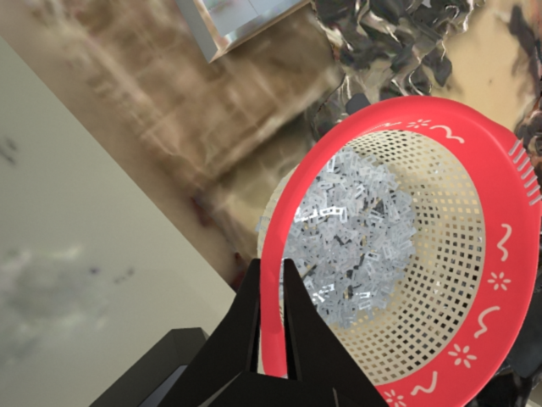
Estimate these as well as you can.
greater camera distance (the parts tray seen at (196, 19), the point at (285, 188)): the parts tray seen at (196, 19)
camera distance difference the red rimmed sieve basket seen at (471, 145) vs the point at (310, 159): 0.042 m
depth of the point at (501, 393): 0.350 m
depth gap the point at (489, 196) vs the point at (298, 328): 0.094 m
the point at (473, 138) distance from lens: 0.167 m
the point at (471, 331) camera distance: 0.198 m
